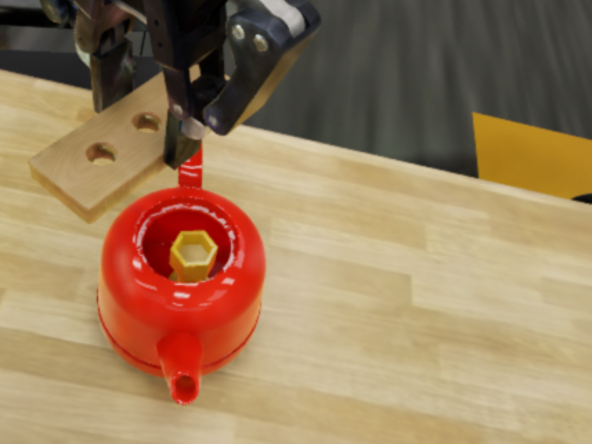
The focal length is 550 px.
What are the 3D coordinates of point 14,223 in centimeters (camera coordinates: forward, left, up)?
(38.4, 20.5, -0.1)

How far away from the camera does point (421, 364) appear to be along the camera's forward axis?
1.305 ft

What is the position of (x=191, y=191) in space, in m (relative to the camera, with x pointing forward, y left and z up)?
(0.333, 0.065, 0.019)

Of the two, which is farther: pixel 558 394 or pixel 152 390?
pixel 558 394

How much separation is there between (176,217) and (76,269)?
0.080 m

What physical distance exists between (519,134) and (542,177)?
16.8 cm

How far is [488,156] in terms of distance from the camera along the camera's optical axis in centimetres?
166.1

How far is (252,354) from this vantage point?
371 millimetres

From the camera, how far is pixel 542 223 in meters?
0.508

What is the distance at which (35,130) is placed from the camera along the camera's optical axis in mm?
437

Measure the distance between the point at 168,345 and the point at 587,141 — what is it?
182.3cm

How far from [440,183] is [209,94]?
326mm

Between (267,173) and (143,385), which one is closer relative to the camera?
(143,385)

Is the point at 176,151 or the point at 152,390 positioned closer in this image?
the point at 176,151

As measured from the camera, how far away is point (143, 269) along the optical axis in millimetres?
294

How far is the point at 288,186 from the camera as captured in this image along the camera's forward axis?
1.526ft

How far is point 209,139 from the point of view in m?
0.475
